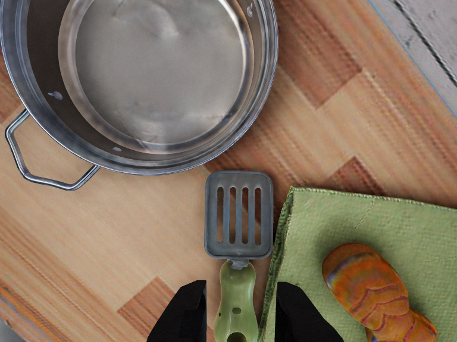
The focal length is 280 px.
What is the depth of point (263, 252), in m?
0.138
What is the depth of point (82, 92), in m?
0.137
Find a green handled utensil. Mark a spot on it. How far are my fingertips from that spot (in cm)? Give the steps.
Where the fingertips would meet: pixel (239, 311), depth ≈ 12.8 cm
Green handled utensil: pixel (238, 314), depth ≈ 14.1 cm
Ahead = object depth - fingertip depth = 14.1 - 12.8 = 1.3 cm
Right of the fingertips ≈ 0.0 cm
Down from the fingertips ≈ 0.8 cm
Total distance = √(ahead² + right² + down²) = √(1.3² + 0.0² + 0.8²) = 1.5 cm
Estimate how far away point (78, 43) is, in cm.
13.4
